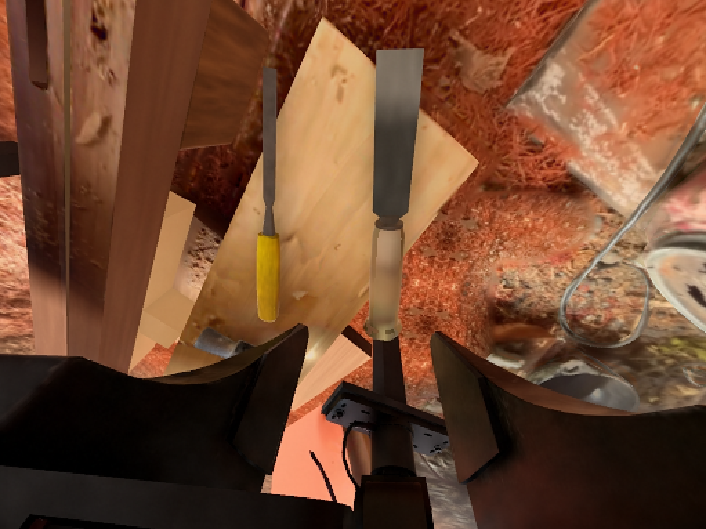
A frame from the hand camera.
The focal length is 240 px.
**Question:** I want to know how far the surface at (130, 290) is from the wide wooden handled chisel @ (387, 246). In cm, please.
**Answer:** around 43.8 cm

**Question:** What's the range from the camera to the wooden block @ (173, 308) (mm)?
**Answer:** around 512 mm

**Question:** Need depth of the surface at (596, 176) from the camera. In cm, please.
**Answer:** around 38.0 cm

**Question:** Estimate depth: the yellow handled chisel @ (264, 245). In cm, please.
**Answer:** around 23.6 cm

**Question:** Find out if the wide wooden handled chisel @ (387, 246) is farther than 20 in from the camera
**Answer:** no

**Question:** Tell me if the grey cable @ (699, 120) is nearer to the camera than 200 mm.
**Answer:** no

